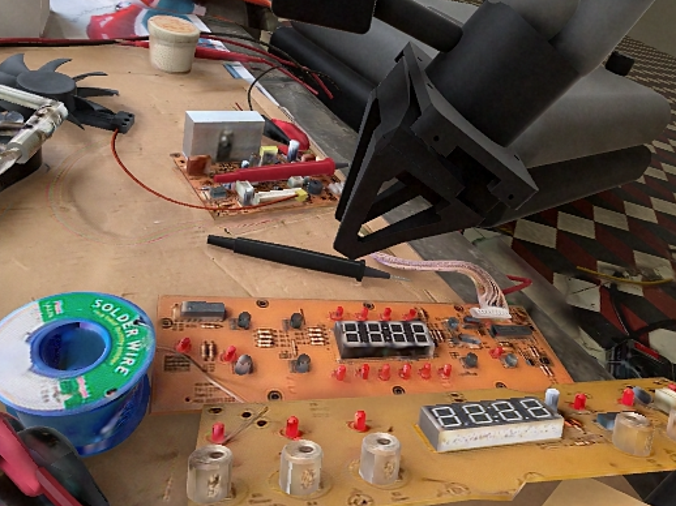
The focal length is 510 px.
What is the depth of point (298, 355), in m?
0.24
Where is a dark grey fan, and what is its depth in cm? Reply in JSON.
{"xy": [68, 89], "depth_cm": 34.9}
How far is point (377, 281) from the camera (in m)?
0.32
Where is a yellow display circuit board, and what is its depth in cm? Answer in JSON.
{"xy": [262, 475], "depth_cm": 16.8}
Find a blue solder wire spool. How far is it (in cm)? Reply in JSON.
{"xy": [29, 367], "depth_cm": 17.2}
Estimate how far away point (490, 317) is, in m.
0.31
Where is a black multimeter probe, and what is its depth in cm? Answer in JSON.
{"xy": [315, 264], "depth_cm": 29.9}
